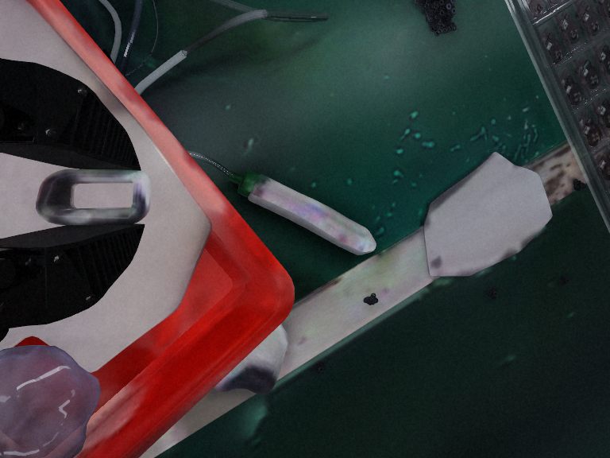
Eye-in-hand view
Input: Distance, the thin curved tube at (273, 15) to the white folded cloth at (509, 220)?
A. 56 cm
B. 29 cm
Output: B.
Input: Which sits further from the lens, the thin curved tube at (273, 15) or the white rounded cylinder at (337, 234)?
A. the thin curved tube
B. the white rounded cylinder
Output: B.
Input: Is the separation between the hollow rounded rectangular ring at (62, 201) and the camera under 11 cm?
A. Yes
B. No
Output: B.
